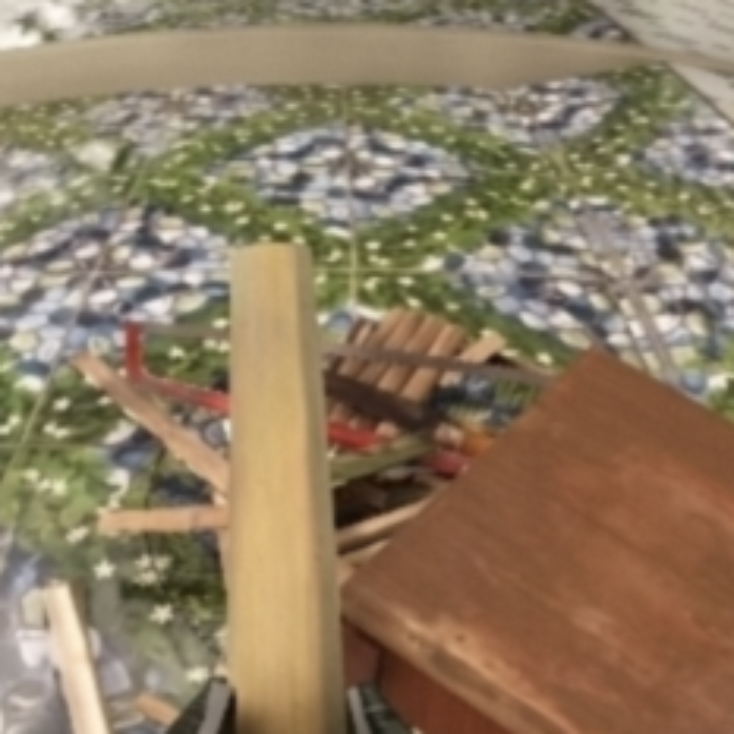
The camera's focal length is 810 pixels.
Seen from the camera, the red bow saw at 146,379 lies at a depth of 35.0 inches.
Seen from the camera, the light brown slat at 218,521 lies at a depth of 28.5 inches.
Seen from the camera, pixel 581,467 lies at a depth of 14.4 inches.
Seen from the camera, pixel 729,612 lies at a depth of 11.9 inches.
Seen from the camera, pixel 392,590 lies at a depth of 12.0 inches.
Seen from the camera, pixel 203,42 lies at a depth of 74.4 inches.
